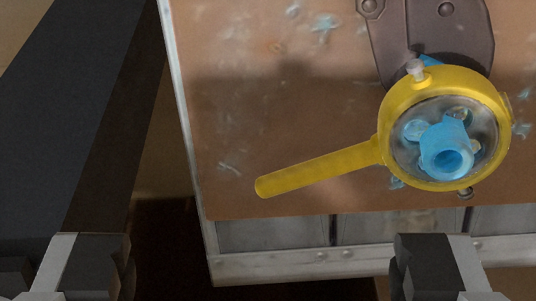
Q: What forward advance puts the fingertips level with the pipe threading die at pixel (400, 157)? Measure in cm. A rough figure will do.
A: 12
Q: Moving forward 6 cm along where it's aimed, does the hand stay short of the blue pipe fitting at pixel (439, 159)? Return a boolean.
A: true
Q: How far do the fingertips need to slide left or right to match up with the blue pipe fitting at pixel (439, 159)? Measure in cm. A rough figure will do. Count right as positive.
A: 8
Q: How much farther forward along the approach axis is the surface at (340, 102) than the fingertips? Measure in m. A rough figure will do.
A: 0.21
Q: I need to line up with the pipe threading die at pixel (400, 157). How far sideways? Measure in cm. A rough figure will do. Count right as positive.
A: 6
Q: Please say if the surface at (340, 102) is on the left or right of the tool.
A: right
